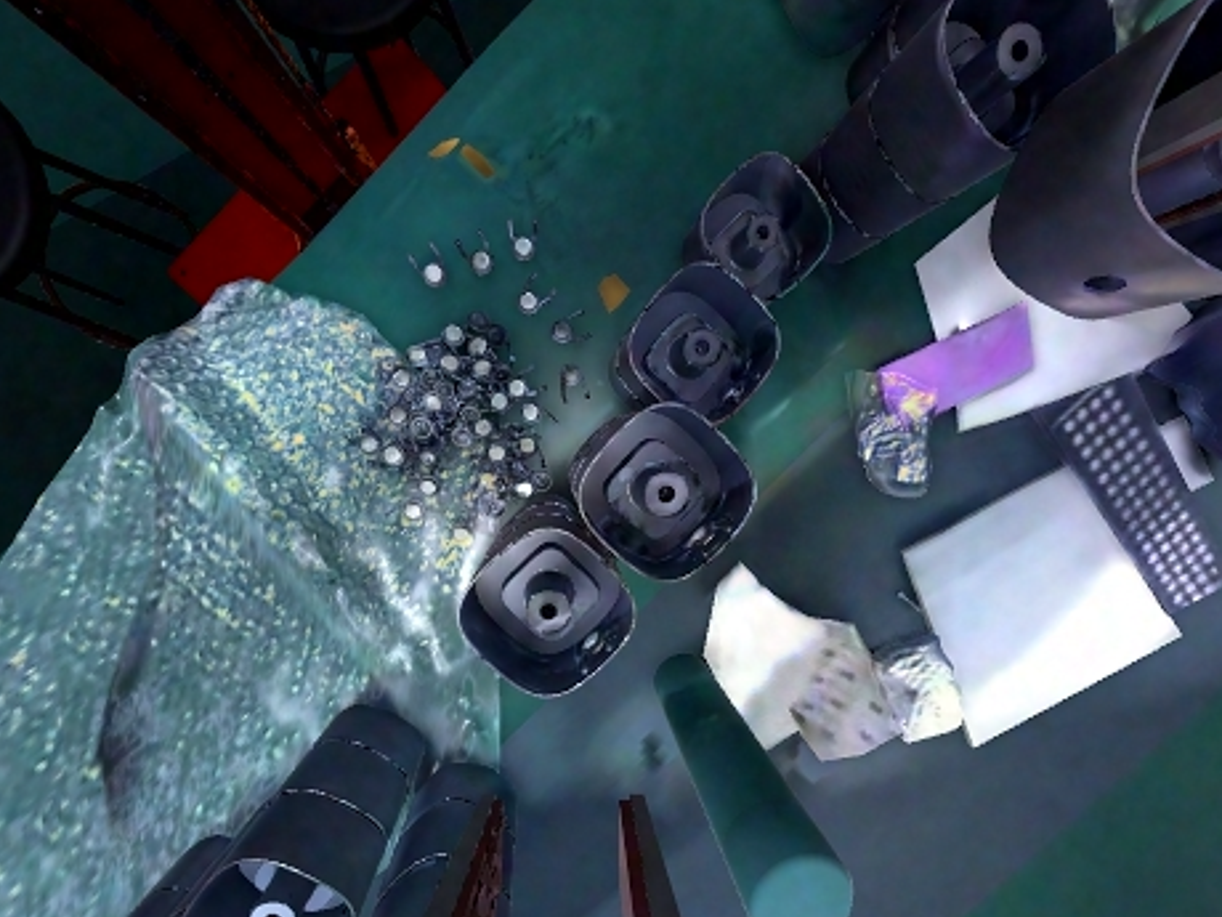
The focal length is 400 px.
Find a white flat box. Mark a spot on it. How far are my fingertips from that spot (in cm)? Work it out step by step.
Where the fingertips would meet: pixel (562, 838), depth ≈ 10.0 cm
White flat box: pixel (1029, 567), depth ≈ 37.8 cm
Ahead = object depth - fingertip depth = 37.8 - 10.0 = 27.8 cm
Right of the fingertips ≈ 41.9 cm
Down from the fingertips ≈ -2.1 cm
Distance = sqrt(ahead^2 + right^2 + down^2) = sqrt(27.8^2 + 41.9^2 + (-2.1)^2) = 50.3 cm
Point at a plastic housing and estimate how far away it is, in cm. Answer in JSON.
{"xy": [715, 471], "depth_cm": 24.8}
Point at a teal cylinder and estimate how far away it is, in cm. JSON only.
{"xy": [792, 891], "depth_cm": 18.6}
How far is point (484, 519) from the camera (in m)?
0.316
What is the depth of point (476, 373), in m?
0.297
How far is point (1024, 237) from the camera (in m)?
0.154
